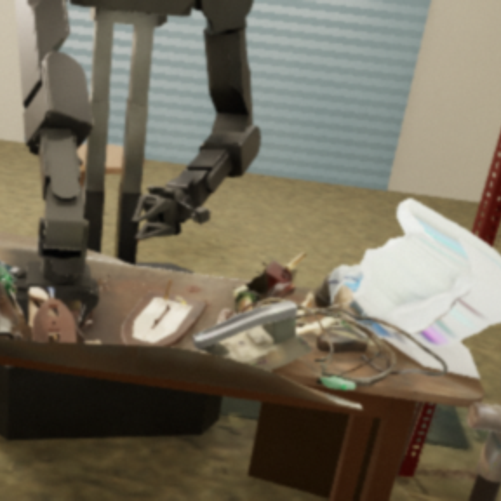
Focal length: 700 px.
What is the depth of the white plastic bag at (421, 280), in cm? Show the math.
True span ≈ 25.6 cm
Opposite edges: (368, 250), (495, 323)
Apparent span = √((495 - 368)² + (323 - 250)²) = 146 px
Distance = focal length · true span / apparent span = 700 · 25.6 / 146 = 122.7 cm
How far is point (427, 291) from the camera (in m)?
1.288
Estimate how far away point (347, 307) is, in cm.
132.9
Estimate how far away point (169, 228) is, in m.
1.423
